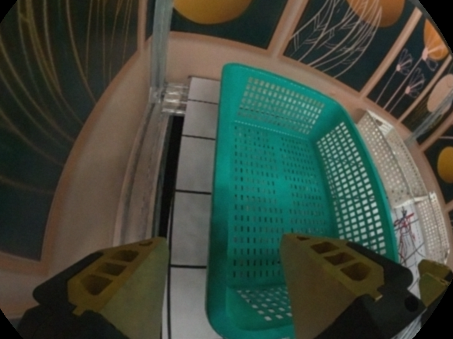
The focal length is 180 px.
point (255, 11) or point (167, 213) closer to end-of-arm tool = point (167, 213)
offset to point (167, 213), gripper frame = left: 9.0 cm, down: 10.9 cm, forward: 18.3 cm
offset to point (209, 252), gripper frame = left: 0.9 cm, down: 2.0 cm, forward: 1.3 cm
